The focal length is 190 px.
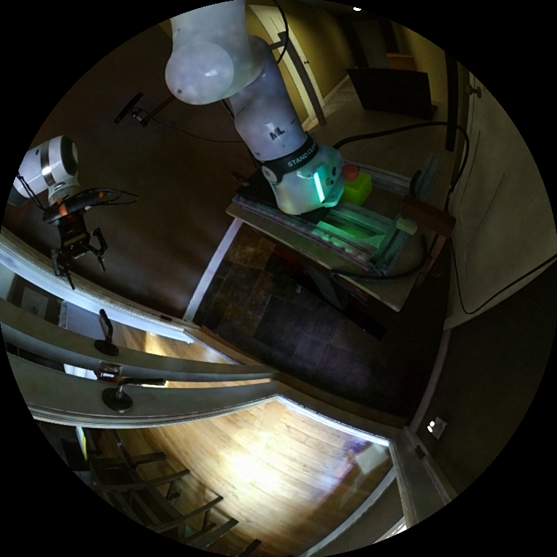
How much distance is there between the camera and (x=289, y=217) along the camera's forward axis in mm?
438

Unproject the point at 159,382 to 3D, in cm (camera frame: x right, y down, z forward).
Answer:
(-24.5, 21.5, 30.9)

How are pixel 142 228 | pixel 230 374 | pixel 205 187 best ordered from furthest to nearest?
1. pixel 205 187
2. pixel 142 228
3. pixel 230 374

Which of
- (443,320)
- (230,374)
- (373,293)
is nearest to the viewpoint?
(373,293)

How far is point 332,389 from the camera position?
0.897 m

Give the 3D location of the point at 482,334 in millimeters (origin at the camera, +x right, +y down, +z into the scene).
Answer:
(698, 192, 378)

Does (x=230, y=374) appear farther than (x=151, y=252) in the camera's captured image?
No

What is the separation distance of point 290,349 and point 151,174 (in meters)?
1.405

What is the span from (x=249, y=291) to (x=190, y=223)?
673 mm

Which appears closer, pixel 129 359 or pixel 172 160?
pixel 129 359

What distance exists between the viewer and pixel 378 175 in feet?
1.253

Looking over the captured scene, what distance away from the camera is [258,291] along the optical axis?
1.350 meters

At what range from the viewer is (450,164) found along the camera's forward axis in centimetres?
34.0

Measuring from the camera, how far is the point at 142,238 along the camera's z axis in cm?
101.5

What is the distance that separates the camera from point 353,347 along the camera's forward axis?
0.950 m

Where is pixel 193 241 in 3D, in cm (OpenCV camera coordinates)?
(-64.7, -28.4, 136.1)

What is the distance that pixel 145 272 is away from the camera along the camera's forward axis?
3.560ft

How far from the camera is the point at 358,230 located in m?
0.390

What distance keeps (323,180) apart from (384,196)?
0.175 meters

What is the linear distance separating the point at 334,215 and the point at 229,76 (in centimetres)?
35.6

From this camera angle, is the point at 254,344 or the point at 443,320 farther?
the point at 254,344

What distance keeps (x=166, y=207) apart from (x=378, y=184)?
1248 millimetres

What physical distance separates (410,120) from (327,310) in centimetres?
107.3
